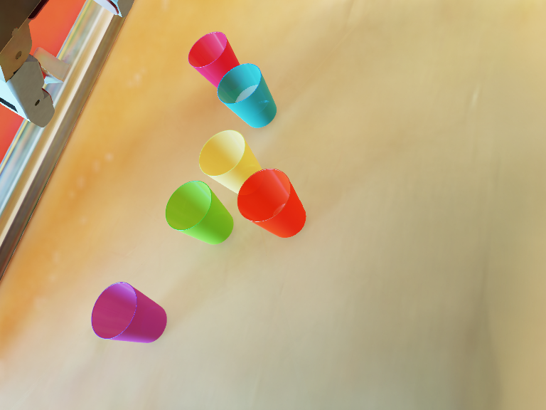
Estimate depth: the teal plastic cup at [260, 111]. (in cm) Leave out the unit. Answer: 73.7
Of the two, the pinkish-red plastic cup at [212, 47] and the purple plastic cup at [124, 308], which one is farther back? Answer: pinkish-red plastic cup
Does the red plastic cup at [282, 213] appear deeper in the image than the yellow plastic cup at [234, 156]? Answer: no
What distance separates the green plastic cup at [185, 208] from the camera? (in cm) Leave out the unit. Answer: 70.0
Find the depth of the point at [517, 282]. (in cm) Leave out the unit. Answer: 51.0
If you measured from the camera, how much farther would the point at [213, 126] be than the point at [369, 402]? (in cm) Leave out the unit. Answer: 31.1
